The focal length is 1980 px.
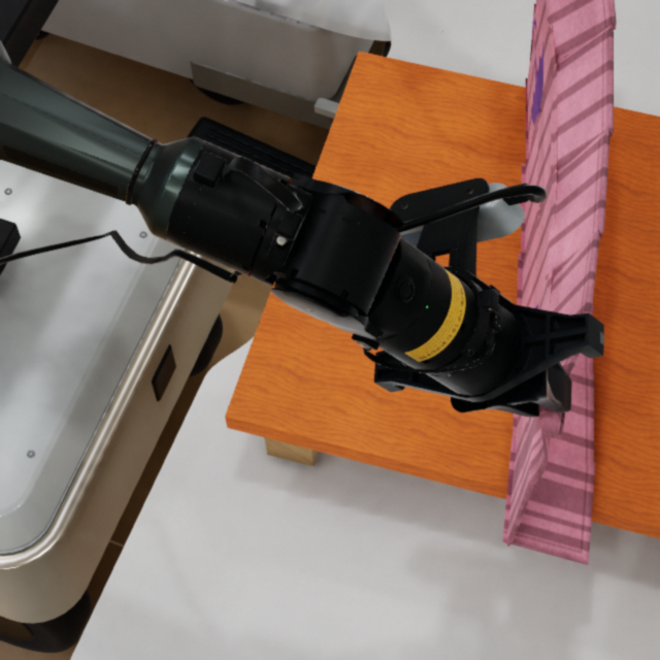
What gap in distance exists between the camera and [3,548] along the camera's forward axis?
6.435 feet

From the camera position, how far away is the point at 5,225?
6.831ft

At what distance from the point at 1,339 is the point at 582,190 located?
872 millimetres

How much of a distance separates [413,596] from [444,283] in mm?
519

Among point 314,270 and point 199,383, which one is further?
point 199,383

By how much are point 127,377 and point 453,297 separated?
100.5 cm

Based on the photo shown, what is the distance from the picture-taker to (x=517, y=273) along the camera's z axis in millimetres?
1566

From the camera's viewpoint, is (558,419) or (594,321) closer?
(594,321)

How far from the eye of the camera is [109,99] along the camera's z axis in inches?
106.03

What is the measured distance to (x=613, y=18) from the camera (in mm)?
1380

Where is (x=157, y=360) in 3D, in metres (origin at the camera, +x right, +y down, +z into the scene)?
(-0.183, 0.032, 2.090)

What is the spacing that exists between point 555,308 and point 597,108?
148 mm

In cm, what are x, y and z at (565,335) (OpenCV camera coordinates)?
(13.4, 0.3, 112.3)

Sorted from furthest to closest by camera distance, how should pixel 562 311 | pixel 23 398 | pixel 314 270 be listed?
pixel 23 398 → pixel 562 311 → pixel 314 270

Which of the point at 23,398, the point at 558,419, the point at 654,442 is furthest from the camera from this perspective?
the point at 23,398

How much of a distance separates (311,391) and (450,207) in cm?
44.7

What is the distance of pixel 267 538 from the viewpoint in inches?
61.95

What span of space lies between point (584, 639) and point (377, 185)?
400mm

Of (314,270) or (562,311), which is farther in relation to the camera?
(562,311)

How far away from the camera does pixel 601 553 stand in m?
1.554

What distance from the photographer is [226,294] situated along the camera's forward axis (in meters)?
2.262

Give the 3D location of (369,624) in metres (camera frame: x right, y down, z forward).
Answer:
(0.031, 0.229, 1.535)

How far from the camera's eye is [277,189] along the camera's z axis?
97.2 cm
